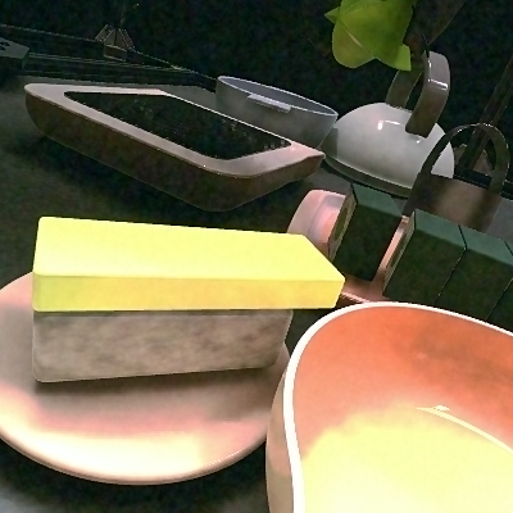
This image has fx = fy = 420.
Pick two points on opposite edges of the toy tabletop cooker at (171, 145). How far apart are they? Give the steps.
Actual span ≈ 15.0 cm
Edges: (24, 89), (279, 187)
Apparent span = √((279 - 24)² + (187 - 89)²) = 273 px
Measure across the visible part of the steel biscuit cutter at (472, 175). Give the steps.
Actual span ≈ 6.0 cm
Edges: (423, 165), (503, 182)
Apparent span = √((503 - 423)² + (182 - 165)²) = 82 px
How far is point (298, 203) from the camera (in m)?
0.298
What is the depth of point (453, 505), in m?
0.107
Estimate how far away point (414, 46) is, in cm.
17.3
